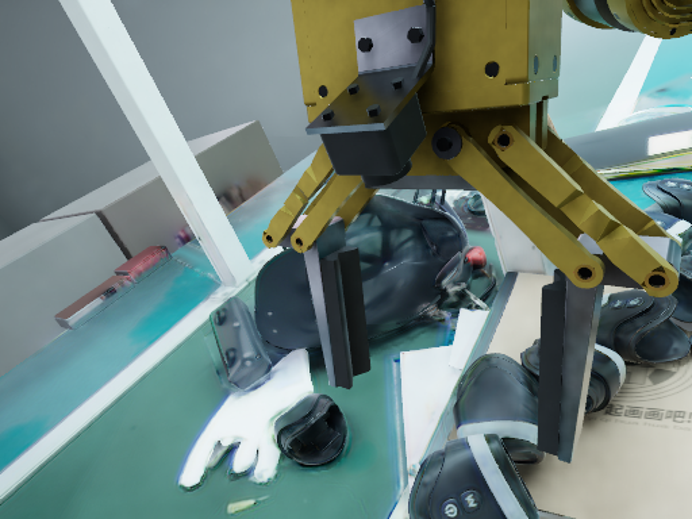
The black rounded shell at (x=296, y=429) to the spot at (x=106, y=343), how far in centimetres? Answer: About 48.3 centimetres, straight-line.
Could you estimate how far the white glove at (x=268, y=396) is from the camera in centimetres? Answer: About 43.6 centimetres.
The spot at (x=214, y=372) and the spot at (x=676, y=266): which is further from the camera? Answer: The spot at (x=214, y=372) is more distant.
Estimate, in the real 3D scene, the distance from the spot at (x=521, y=471) to the white glove at (x=268, y=396). In centimetres, please. Answer: Around 24.1 centimetres.
Which is closer: the spot at (x=560, y=256), the spot at (x=521, y=471)? Answer: The closer one is the spot at (x=560, y=256).
